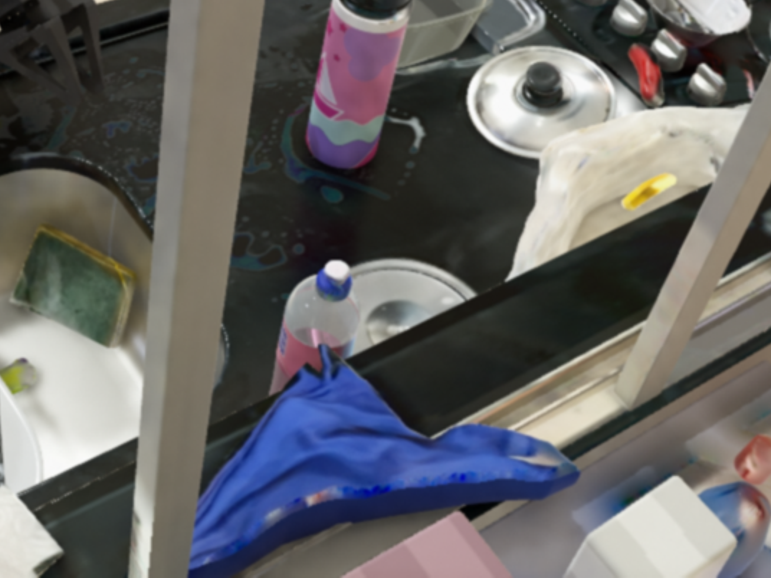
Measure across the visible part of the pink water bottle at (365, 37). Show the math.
Real size: about 7.1 cm
Opposite edges: (326, 31), (402, 44)
Size in pixels = sqrt((402 - 326)^2 + (44 - 31)^2) = 77 px
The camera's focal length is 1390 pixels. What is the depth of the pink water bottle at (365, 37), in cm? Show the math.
Depth = focal length * real size / size in pixels = 1390 * 7.1 / 77 = 128.2 cm
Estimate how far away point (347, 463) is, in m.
0.80
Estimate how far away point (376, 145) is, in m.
1.37
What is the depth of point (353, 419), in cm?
83.7
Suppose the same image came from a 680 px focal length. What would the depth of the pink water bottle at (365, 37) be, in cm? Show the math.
Depth = focal length * real size / size in pixels = 680 * 7.1 / 77 = 62.7 cm
